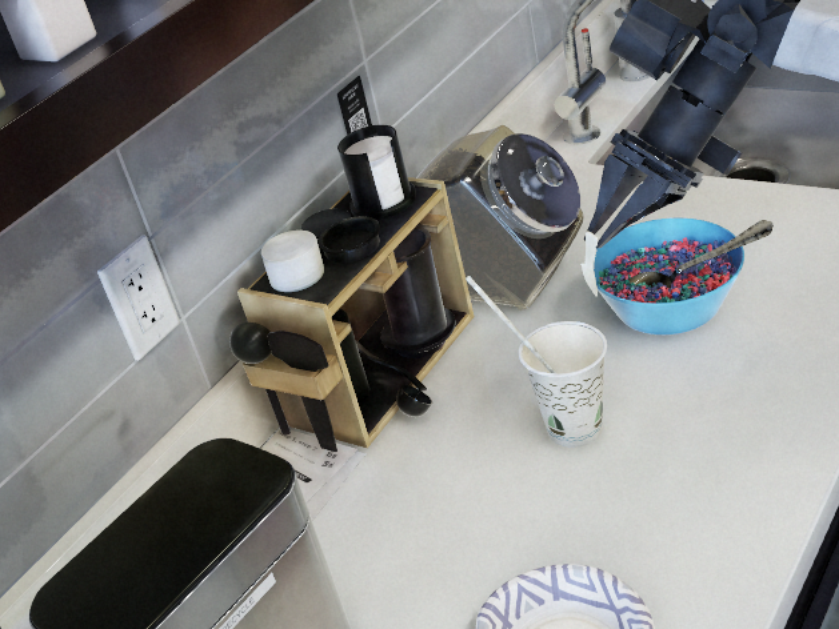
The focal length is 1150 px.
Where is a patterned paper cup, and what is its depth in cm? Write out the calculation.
Pixel: (572, 361)
Edge pixels: (562, 321), (562, 446)
Apparent span = 446 − 321 = 125 px
True span ≈ 13.2 cm
Depth = focal length × true span / apparent span = 1150 × 13.2 / 125 = 121.4 cm
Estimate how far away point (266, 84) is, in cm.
126.5
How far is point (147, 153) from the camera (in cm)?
114.2
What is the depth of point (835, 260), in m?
1.362
